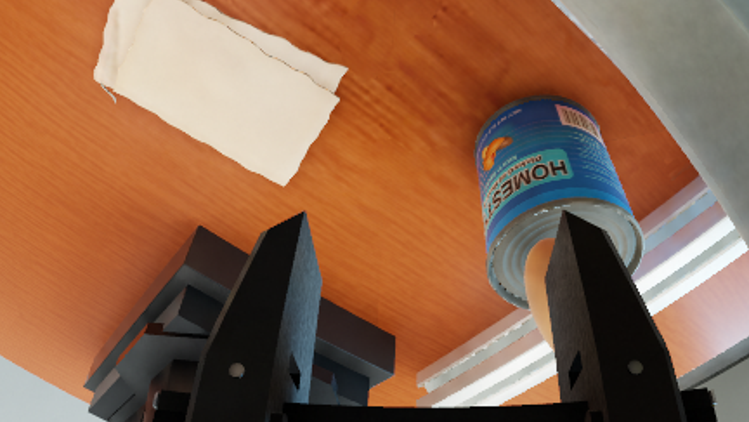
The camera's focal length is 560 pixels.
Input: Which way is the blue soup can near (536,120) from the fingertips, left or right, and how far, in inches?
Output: right by 1.9 in
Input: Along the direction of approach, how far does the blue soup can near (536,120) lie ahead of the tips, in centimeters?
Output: 12.1 cm
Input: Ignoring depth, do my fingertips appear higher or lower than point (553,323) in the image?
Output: higher
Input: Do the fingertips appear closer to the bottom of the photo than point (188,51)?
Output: yes
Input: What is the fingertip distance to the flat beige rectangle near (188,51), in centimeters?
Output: 18.4 cm
